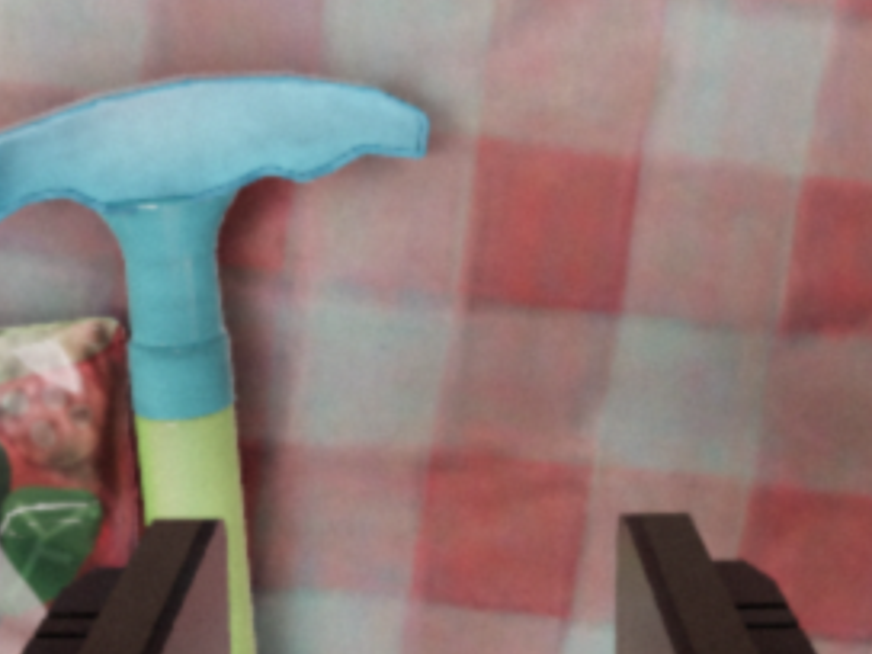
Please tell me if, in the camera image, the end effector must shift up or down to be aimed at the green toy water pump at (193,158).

Up

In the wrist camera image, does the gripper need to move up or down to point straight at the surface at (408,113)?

Up

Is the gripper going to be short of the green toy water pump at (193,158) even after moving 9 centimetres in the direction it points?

Yes

